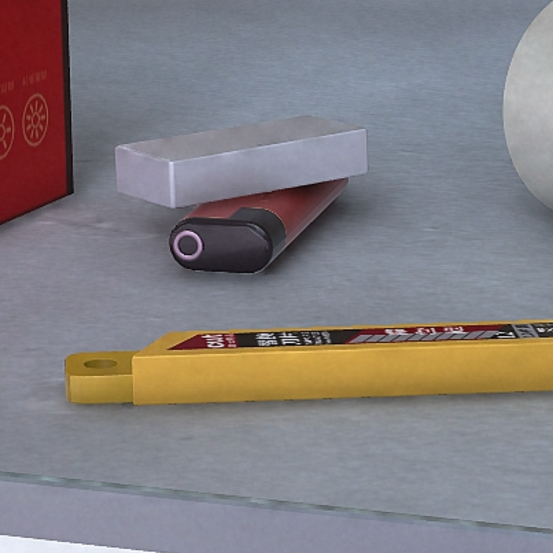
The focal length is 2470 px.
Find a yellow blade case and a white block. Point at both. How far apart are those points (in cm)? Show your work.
Yellow blade case: at (265, 362), depth ≈ 42.1 cm
White block: at (291, 146), depth ≈ 52.5 cm
Difference across the image ≈ 4.5 cm
Depth difference = 52.5 - 42.1 = 10.4 cm
Straight-line distance = √(difference across the image² + depth difference²) = √(4.5² + 10.4²) = 11.3 cm
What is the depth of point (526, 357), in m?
0.425
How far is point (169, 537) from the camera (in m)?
0.257
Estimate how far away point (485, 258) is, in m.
0.519
